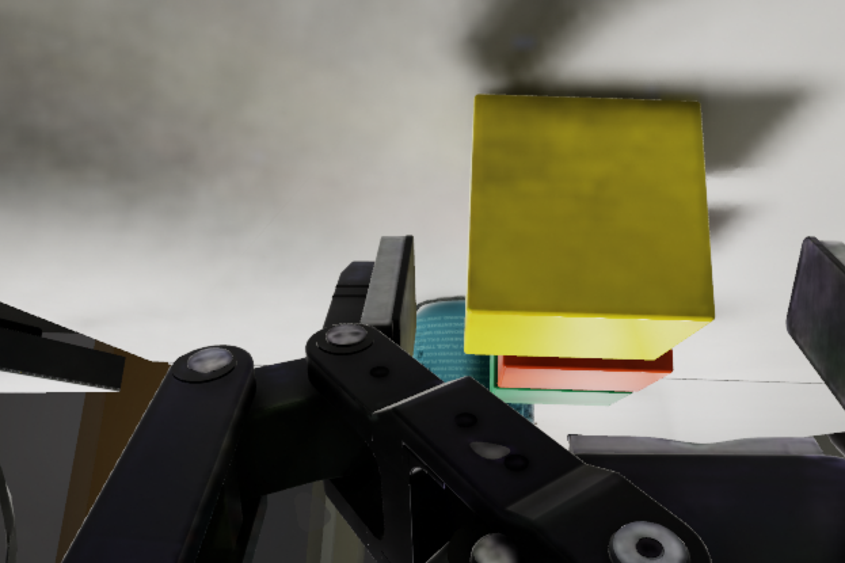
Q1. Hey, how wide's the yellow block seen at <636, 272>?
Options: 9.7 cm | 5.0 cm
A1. 5.0 cm

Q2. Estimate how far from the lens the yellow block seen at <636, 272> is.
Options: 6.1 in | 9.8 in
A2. 6.1 in

